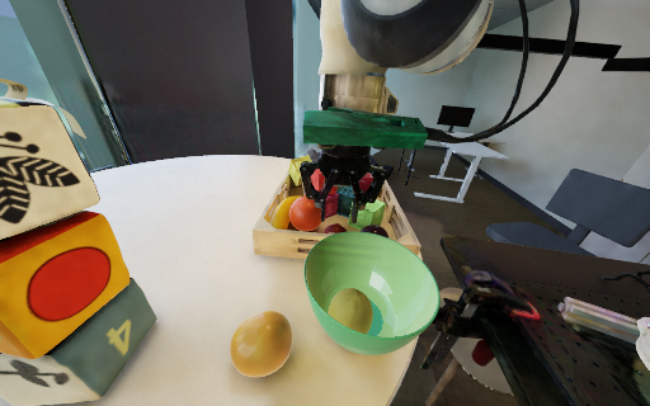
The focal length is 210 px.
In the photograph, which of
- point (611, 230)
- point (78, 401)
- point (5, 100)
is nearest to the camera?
point (5, 100)

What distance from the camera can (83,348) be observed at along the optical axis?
6.85 inches

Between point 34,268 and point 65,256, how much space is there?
0.01 meters

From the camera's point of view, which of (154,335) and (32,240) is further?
(154,335)

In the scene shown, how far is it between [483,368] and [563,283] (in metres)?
0.64

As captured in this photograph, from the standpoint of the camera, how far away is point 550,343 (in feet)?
0.97

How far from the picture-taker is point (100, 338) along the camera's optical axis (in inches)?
7.41

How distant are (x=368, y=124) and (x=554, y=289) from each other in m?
0.47

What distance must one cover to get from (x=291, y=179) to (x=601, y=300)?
2.190ft

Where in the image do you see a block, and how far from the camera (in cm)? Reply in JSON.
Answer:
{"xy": [41, 182], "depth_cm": 13.8}

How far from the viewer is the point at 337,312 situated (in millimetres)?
235

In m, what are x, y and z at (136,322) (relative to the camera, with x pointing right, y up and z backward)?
(-0.202, -0.128, -0.225)

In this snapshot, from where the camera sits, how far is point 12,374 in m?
0.16

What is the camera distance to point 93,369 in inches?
7.22

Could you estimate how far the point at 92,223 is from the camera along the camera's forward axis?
17.0 centimetres

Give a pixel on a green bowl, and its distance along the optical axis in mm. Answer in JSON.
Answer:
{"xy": [354, 256], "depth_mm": 321}

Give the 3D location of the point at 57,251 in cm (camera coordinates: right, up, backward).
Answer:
(-18.9, -3.5, -14.9)

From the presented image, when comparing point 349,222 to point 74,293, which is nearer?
point 74,293

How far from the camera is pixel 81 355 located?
17.3 centimetres

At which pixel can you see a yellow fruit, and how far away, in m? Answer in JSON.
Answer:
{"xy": [269, 331], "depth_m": 0.205}
